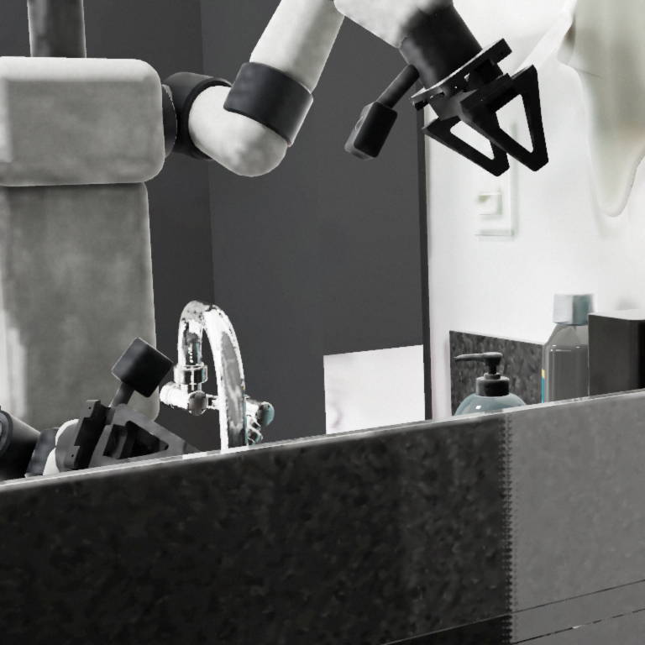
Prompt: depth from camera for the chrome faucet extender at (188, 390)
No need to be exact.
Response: 0.9m

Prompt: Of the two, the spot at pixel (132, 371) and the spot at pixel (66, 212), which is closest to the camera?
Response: the spot at pixel (132, 371)

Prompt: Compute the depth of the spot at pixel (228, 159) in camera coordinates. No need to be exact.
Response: 1.2m

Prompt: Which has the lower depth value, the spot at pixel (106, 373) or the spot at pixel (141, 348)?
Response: the spot at pixel (141, 348)

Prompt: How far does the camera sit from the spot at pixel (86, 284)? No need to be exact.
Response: 1.2m

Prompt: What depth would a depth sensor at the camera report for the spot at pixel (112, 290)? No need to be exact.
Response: 1.3m

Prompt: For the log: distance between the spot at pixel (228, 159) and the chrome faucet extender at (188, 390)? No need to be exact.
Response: 0.4m

